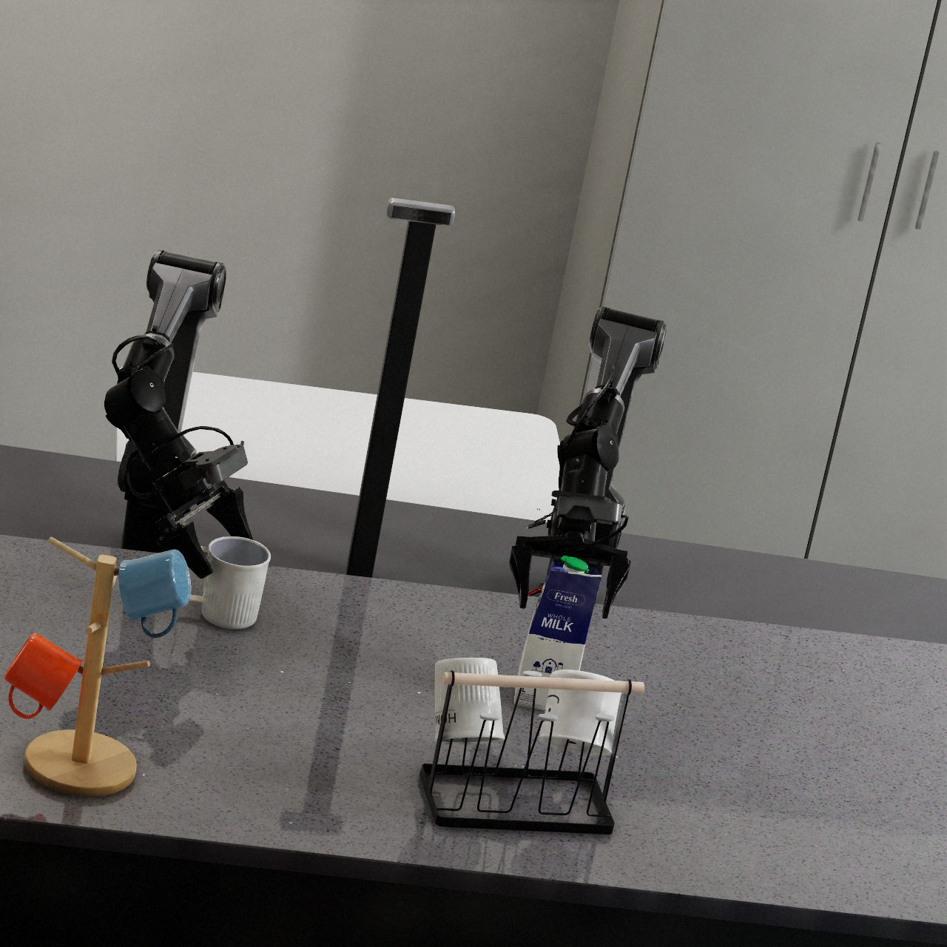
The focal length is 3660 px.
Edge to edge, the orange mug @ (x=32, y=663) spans 0.07 metres.
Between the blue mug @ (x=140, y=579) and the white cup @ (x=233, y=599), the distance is 0.50 metres.
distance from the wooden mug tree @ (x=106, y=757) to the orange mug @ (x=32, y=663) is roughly 0.17 metres
